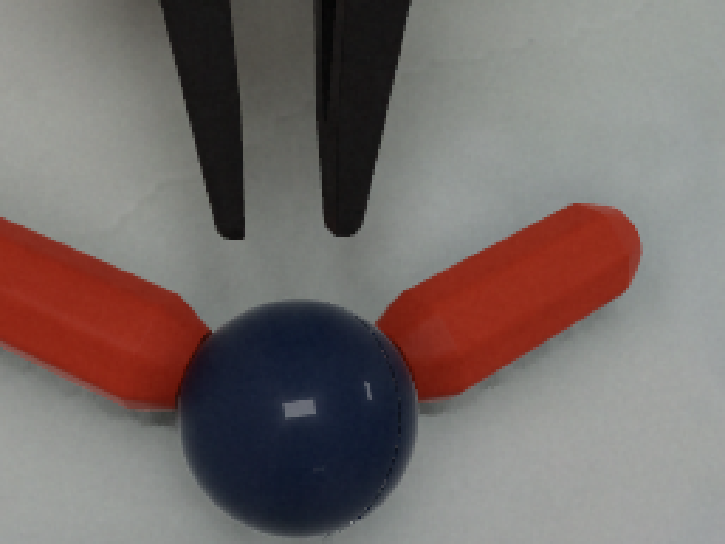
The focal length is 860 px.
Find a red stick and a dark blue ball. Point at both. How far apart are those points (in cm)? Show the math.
Red stick: at (483, 322), depth ≈ 12.3 cm
Dark blue ball: at (320, 398), depth ≈ 10.7 cm
Offset in the image plane ≈ 2.8 cm
Depth offset = 12.3 - 10.7 = 1.6 cm
Total distance = √(offset in the image plane² + depth offset²) = √(2.8² + 1.6²) = 3.2 cm
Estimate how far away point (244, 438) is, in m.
0.11
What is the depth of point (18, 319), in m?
0.12
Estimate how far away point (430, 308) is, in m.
0.12
